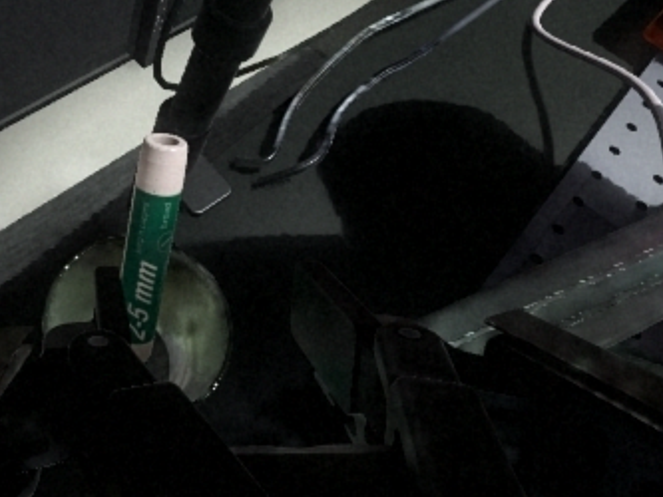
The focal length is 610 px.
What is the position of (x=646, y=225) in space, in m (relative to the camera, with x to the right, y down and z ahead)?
(0.124, -0.015, 0.357)

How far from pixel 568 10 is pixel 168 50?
120.2 cm

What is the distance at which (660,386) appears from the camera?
12.8cm

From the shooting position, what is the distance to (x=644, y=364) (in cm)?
34.8

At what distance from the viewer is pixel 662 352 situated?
0.380 m

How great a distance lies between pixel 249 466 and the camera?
0.319 ft

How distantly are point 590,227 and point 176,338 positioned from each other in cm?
23.6

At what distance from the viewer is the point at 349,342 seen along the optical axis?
0.147m

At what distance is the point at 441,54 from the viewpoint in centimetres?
43.8

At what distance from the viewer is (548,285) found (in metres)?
0.318

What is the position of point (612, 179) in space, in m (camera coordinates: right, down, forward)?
(0.134, -0.043, 0.424)

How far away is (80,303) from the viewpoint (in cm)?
24.5
